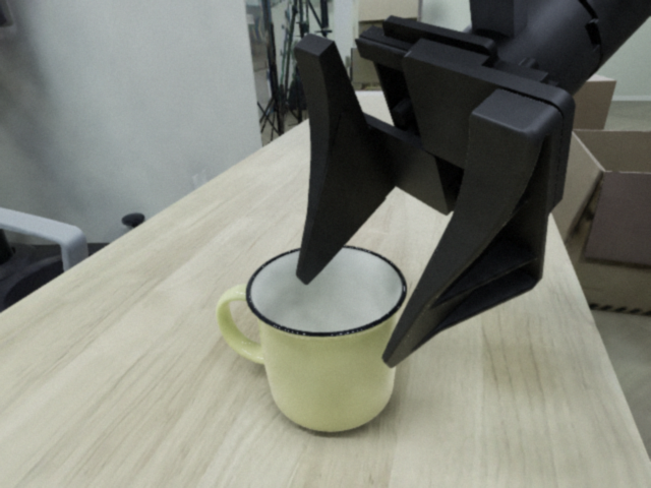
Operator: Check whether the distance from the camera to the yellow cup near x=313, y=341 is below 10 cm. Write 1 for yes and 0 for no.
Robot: 0
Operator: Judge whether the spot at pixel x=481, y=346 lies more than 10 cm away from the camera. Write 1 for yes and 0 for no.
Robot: 1
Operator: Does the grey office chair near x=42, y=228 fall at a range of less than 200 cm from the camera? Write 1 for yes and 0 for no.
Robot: 1
